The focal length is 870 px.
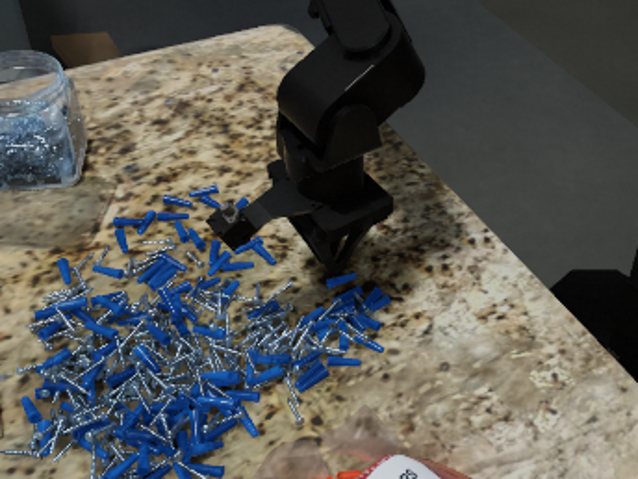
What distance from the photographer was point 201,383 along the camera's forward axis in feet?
2.482

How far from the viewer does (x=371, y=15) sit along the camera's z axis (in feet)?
2.219

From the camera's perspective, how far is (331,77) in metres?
0.680

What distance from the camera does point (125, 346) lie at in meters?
0.799

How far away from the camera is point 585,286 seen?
1535 millimetres

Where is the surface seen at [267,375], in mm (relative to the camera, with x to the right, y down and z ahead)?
(-37, 111, 762)

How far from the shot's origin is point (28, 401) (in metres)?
0.764

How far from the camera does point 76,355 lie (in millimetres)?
797

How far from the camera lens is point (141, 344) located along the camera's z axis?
794 mm

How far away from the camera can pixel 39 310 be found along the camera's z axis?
831mm
